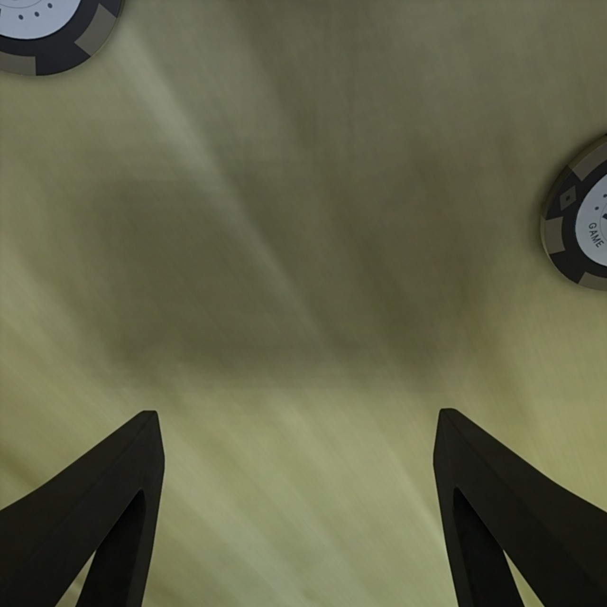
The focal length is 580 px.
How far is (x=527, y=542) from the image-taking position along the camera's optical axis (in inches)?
2.81

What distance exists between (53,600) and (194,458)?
11.1 centimetres

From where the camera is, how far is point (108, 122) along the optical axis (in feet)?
0.39

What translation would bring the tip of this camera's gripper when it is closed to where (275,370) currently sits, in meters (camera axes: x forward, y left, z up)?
(0.043, 0.007, 0.008)

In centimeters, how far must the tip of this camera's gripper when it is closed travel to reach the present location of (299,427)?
5.7

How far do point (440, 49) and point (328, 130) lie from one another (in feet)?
0.09

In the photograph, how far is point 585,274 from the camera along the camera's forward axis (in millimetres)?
135

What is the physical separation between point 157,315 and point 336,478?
7.9 centimetres

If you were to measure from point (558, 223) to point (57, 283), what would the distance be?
0.385 ft

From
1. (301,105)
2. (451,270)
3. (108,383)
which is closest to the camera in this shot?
(301,105)

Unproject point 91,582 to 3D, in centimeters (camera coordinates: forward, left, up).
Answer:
(9.4, 3.4, -4.5)

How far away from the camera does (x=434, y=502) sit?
0.619 feet

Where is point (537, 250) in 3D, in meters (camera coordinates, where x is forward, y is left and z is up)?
(0.135, -0.054, 0.012)

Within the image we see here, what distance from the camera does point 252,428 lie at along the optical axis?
17.0cm

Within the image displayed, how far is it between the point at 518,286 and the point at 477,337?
0.02m

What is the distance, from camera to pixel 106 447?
9.1 cm

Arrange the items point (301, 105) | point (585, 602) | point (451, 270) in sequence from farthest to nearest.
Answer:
point (451, 270), point (301, 105), point (585, 602)

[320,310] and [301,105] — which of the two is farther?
[320,310]

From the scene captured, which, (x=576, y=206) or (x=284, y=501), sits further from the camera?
(x=284, y=501)

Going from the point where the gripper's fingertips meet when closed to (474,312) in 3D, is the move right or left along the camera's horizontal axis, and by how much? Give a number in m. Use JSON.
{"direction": "right", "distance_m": 0.044}

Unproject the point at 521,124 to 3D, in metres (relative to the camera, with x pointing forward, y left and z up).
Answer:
(0.119, -0.045, 0.036)

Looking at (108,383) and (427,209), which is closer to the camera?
(427,209)

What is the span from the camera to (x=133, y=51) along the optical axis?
0.11 metres

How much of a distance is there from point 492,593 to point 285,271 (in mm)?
79

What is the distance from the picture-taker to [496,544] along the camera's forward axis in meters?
0.10

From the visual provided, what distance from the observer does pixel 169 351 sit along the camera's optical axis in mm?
154

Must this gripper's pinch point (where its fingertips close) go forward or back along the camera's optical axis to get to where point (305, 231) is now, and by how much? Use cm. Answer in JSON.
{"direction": "forward", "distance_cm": 1.9}
